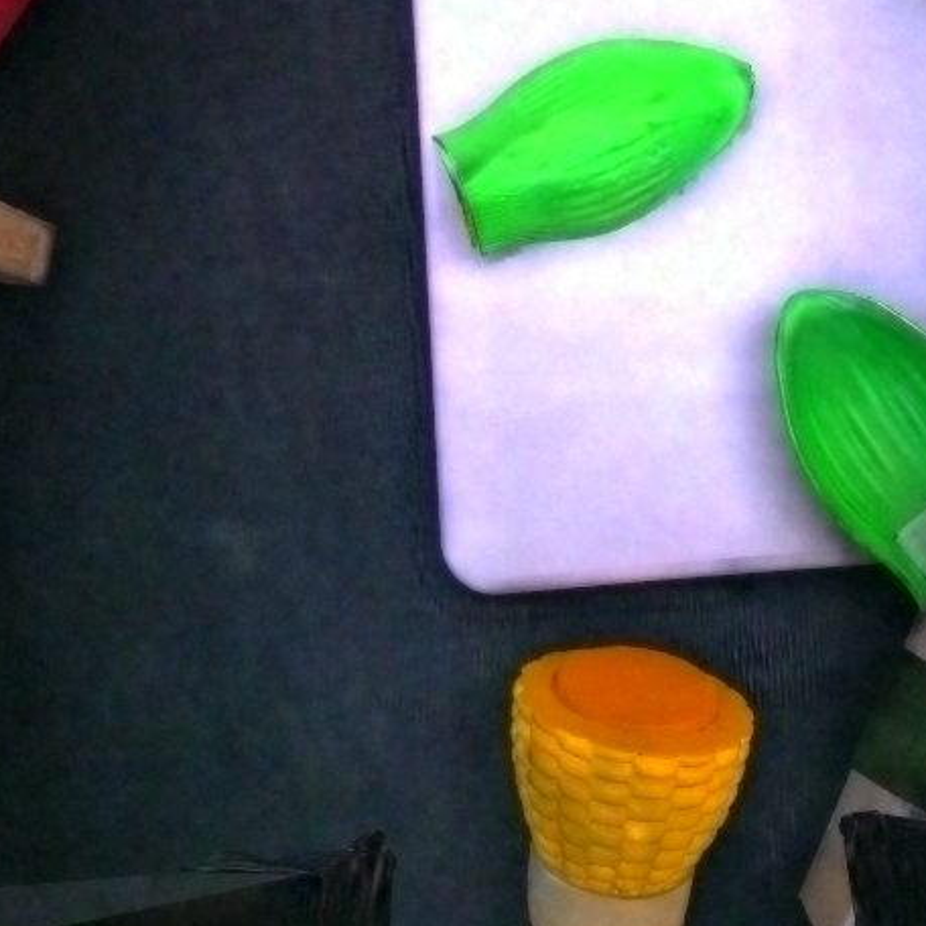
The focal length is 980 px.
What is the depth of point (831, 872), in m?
0.164
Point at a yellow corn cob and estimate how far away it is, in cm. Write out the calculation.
Pixel: (673, 764)
Opposite edges: (524, 807), (728, 807)
Size in the image = 728 - 524 = 204 px
True size: about 3.2 cm
Depth = focal length * true size / size in the image = 980 * 3.2 / 204 = 15.4 cm
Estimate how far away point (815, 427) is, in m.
0.172
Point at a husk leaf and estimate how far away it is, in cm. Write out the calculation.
Pixel: (541, 175)
Opposite edges: (454, 189), (755, 81)
Size in the image = sqrt((755 - 454)^2 + (189 - 81)^2) = 320 px
True size: about 5.8 cm
Depth = focal length * true size / size in the image = 980 * 5.8 / 320 = 17.8 cm
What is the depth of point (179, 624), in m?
0.182
